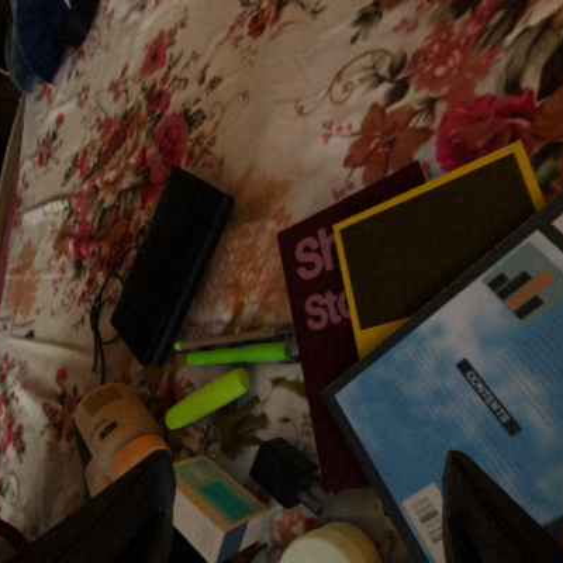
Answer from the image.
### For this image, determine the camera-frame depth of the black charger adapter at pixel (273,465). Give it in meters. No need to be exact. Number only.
0.27

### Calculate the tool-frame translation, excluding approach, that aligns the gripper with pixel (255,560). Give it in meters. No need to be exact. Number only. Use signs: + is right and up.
-0.05, -0.23

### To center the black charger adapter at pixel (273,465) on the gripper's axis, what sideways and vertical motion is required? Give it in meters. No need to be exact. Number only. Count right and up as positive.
-0.03, -0.14

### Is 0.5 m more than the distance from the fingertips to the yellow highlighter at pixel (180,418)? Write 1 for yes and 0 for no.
1

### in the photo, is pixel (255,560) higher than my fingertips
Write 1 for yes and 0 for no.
0

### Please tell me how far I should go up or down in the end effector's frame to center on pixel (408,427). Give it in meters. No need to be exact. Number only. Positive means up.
-0.07

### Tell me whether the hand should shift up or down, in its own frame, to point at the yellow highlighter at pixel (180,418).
down

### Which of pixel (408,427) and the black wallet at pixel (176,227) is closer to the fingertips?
pixel (408,427)

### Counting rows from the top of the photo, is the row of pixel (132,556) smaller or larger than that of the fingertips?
larger

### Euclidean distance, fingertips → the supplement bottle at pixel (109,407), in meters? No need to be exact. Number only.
0.34

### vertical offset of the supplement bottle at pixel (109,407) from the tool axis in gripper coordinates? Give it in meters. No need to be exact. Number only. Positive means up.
-0.17

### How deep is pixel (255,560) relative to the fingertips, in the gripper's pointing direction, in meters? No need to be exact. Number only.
0.11

